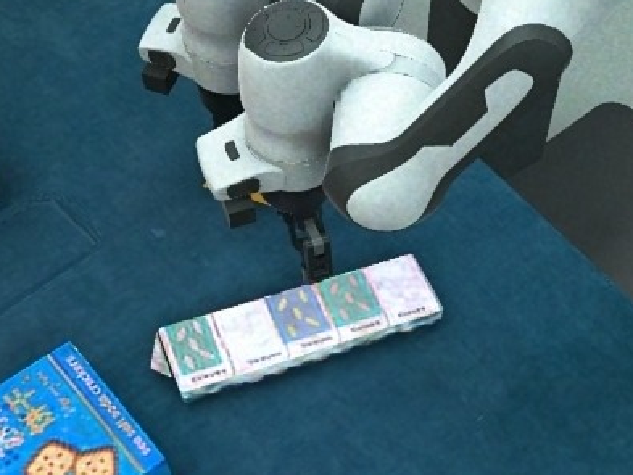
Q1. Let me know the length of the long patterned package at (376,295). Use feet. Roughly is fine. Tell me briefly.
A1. Best guess, 1 foot.

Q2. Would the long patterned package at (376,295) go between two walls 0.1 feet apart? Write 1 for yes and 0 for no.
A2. 0

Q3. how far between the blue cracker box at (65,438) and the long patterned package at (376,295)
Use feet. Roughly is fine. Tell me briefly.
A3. roughly 1 foot

